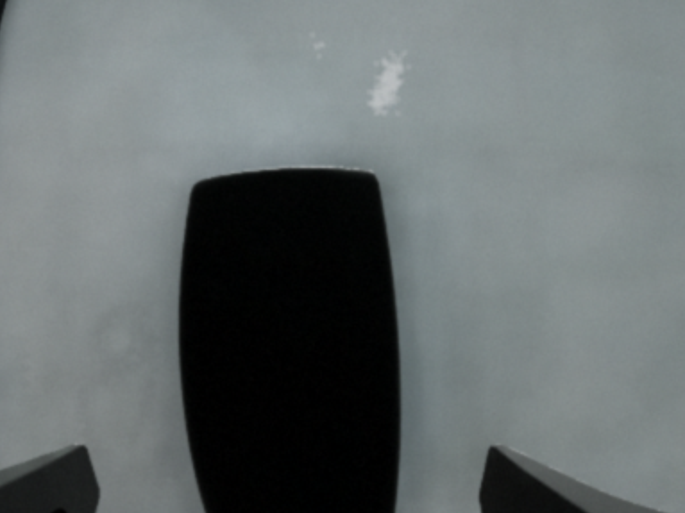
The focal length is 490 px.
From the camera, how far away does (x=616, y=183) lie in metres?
0.16

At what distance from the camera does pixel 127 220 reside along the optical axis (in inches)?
5.96

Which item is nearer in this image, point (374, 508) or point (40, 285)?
point (374, 508)

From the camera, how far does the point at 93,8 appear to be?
0.15 m

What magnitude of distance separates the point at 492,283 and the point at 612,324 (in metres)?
0.05

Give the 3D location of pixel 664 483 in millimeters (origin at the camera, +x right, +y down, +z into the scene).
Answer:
(131, 89, 153)

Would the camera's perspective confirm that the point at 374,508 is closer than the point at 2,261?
Yes

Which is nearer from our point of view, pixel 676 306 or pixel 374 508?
pixel 374 508

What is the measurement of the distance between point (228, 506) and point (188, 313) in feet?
0.16

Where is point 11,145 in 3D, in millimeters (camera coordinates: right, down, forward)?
(-122, -43, 151)

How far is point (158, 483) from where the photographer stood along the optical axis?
14.7 centimetres

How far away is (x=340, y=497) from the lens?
0.353ft

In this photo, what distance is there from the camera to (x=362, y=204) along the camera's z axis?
0.391 feet

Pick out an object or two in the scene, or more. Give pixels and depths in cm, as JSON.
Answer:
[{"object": "black board eraser", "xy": [253, 419], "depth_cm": 10.4}]

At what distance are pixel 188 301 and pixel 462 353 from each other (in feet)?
0.29

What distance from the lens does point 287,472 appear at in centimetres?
10.5

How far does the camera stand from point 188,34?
0.15m

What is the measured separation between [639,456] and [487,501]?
11.3 cm
